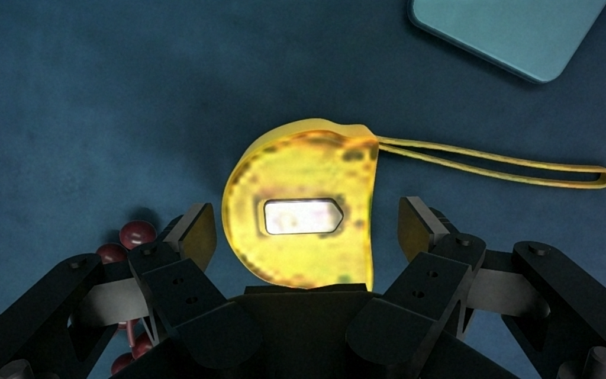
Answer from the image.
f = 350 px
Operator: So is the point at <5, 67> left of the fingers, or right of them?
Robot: Hmm, left.
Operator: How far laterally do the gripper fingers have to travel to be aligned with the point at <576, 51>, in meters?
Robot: Estimate: 0.117 meters right.
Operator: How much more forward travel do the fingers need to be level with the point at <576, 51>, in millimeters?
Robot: 21 millimeters.
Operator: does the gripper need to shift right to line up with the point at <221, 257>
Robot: No.
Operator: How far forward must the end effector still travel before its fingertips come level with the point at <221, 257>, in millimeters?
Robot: Something like 21 millimeters.
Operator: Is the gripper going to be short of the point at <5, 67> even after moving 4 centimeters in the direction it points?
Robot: No.
